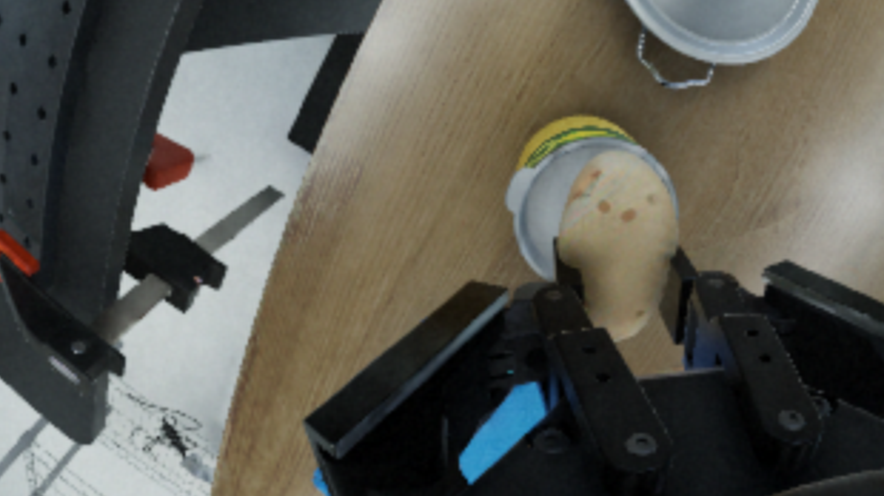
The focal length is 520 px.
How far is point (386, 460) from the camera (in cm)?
7.3
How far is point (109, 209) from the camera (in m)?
0.19
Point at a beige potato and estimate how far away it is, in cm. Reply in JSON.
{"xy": [625, 283], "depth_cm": 13.9}
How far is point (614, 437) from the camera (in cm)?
7.0
